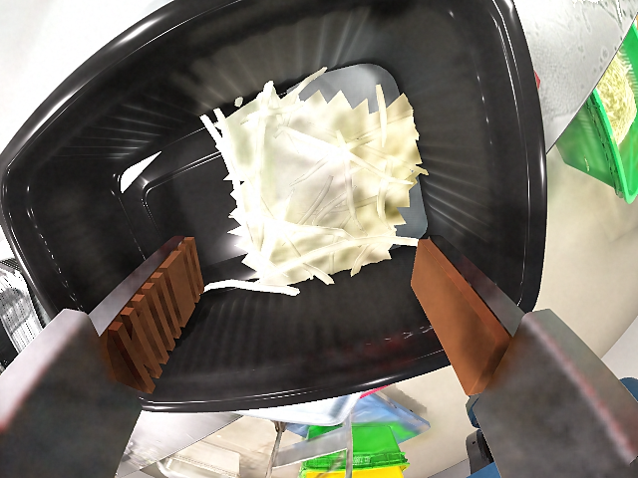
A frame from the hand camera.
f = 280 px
Work out how far pixel [589, 73] is from the camera's viewpoint. Give it in mm.
164
What distance separates pixel [253, 295] from the camera in mm?
128
How far back from the lens is pixel [398, 467] in mm?
1125
Farther one, pixel [78, 139] or pixel [318, 243]?
pixel [318, 243]
In this picture, how far from the camera is pixel [369, 254] in mm?
120
How distant is pixel [398, 467] from pixel [369, 254] in mm?
1639
